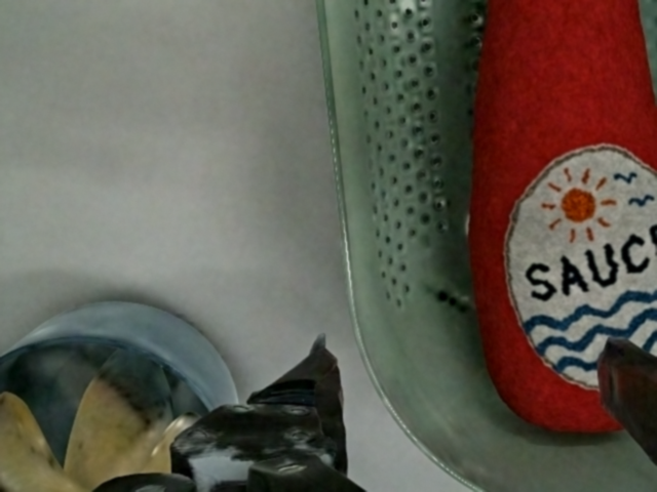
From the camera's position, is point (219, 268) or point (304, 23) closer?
point (304, 23)

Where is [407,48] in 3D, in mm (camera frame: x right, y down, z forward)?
(31, -77, 300)

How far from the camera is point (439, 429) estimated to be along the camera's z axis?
0.872 ft

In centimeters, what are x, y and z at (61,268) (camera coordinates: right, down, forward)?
(-11.4, 0.9, 32.8)

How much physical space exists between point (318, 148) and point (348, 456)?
0.141m

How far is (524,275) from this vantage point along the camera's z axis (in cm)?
25.9

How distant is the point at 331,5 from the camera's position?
0.238m

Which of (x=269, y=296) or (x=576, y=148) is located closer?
(x=576, y=148)

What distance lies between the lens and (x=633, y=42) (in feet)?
0.834

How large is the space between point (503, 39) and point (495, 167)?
43 mm

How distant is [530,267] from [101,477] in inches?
6.71

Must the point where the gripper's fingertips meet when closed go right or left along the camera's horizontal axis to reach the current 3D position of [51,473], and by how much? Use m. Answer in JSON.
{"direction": "left", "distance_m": 0.126}

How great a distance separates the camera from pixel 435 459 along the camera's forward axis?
24.5cm

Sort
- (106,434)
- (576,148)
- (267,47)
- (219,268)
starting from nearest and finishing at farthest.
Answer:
(576,148), (106,434), (267,47), (219,268)

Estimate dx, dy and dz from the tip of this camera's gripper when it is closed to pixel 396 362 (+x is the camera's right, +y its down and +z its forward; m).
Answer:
(-0.010, 0.012, 0.081)

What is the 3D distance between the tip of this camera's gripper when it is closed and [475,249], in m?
0.087

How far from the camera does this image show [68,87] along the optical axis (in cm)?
31.1

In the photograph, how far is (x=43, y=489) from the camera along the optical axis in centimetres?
26.8

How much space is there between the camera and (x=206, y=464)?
4.68 inches

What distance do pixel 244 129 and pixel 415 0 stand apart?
85mm

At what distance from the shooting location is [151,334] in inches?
11.63

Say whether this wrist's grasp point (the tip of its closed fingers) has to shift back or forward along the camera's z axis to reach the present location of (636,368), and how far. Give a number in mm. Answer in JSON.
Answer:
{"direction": "back", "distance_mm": 26}

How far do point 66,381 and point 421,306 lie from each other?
15.7cm

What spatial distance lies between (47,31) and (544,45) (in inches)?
7.52

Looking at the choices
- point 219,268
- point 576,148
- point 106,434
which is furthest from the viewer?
point 219,268

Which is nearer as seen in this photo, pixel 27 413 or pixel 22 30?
pixel 27 413

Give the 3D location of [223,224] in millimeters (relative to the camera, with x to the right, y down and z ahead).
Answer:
(-44, -9, 326)
